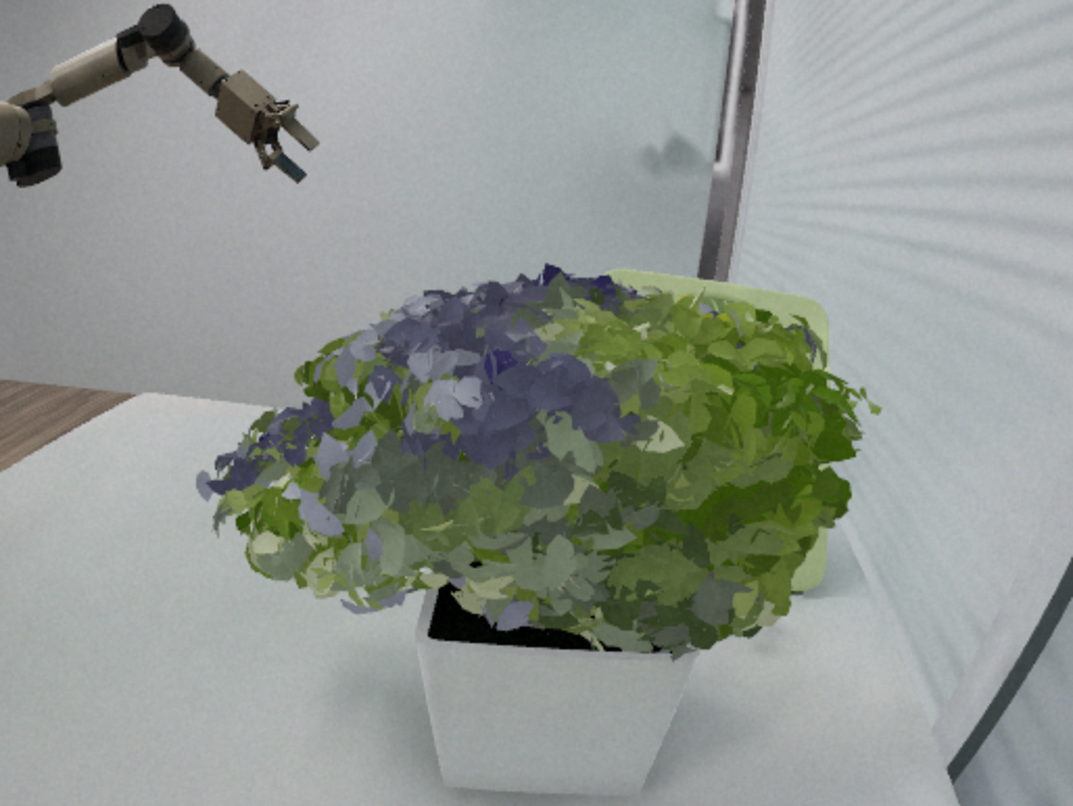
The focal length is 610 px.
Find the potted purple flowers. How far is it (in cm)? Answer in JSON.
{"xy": [581, 435], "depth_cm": 12.6}
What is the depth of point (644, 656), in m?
0.16
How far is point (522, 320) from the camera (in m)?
0.15
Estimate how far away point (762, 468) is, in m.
0.13
